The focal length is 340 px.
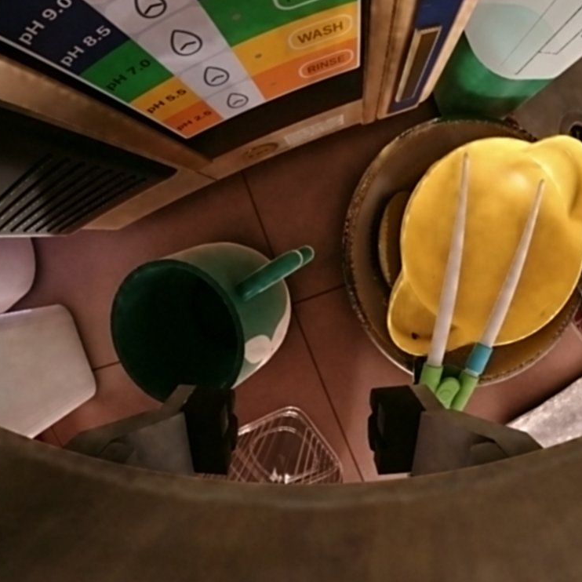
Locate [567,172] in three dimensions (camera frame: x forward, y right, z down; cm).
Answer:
(14.2, 15.7, -6.3)

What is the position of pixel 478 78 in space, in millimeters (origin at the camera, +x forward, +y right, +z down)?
(125, 91, -101)

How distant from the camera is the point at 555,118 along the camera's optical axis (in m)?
0.30

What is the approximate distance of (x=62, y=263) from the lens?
0.26 meters

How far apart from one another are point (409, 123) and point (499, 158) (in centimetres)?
6.5

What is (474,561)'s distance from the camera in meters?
0.02

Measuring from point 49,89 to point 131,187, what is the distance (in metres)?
0.08

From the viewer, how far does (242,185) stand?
0.22 metres

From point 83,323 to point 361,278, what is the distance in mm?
233

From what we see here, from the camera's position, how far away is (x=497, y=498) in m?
0.03

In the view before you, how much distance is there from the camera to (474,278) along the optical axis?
0.649ft

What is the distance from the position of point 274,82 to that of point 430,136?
113 mm

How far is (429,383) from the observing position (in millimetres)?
164

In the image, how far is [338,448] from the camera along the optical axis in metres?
0.24

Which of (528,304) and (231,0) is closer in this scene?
(231,0)

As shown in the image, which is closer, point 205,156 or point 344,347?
point 205,156

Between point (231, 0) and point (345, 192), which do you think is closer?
point (231, 0)
